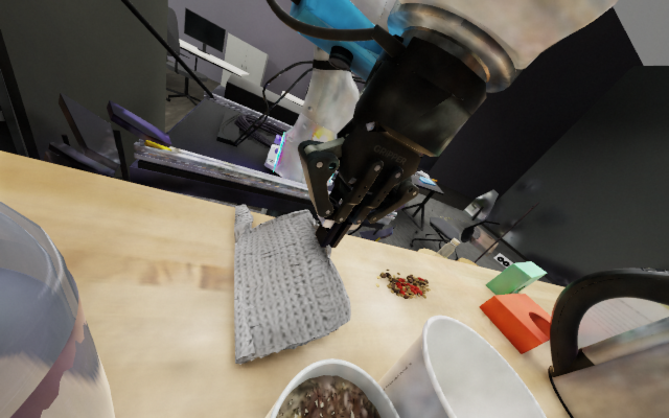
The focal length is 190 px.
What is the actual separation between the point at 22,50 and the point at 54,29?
0.119 meters

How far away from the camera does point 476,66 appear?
0.348 feet

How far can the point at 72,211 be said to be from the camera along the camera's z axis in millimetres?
175

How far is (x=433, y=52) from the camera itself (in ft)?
0.333

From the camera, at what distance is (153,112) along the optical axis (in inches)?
44.22

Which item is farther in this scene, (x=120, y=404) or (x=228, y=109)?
(x=228, y=109)

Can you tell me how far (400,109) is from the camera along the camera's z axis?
115mm

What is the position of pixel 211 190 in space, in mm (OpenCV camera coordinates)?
(-234, -35, 371)

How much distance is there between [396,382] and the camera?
12.6cm

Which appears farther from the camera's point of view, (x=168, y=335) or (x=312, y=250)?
(x=312, y=250)

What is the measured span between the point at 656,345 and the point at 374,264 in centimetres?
31.6

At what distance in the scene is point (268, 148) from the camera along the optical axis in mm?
605

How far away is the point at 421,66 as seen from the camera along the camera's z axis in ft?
0.346

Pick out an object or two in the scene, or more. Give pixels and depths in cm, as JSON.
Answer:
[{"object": "orange toy block", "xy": [520, 327], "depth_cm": 30.0}, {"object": "small white bowl", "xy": [361, 379], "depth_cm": 12.2}, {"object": "green toy block", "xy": [515, 275], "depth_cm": 39.6}]

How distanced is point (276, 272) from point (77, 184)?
8.78 inches

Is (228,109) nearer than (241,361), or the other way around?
(241,361)

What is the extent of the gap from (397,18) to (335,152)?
0.083 m

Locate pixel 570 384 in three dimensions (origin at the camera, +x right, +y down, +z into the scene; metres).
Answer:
(0.307, 0.228, 0.254)
